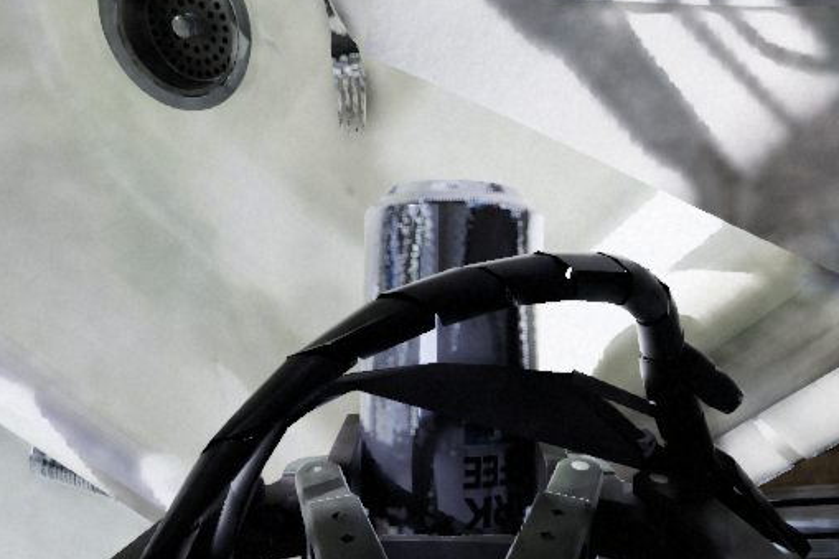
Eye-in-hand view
Question: how much the gripper must go left-right, up-down and front-back for touching the sink strainer in centimetres? Return JSON. Count right and up and forward as positive.
Answer: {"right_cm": -17.9, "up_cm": 20.3, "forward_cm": 24.4}

Question: Should you shift left or right to be lined up with the silver fork? Return JSON.
Answer: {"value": "left"}

Question: Going 10 cm along the direction the fingers point: short of the silver fork still? Return JSON.
Answer: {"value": true}

